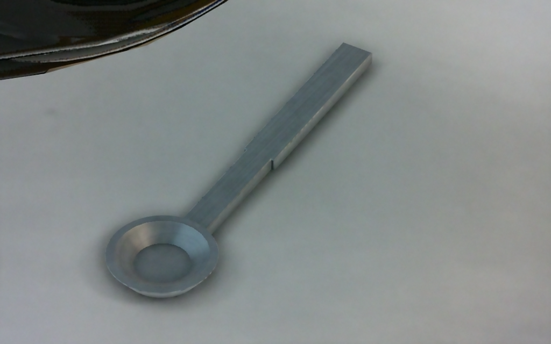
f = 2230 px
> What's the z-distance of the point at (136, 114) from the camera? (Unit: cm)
63.4cm
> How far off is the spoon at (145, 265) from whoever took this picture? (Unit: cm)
58.3cm
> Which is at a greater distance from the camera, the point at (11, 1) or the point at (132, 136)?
the point at (132, 136)
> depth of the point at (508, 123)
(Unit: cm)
63.3cm
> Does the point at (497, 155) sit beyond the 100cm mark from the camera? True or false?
false
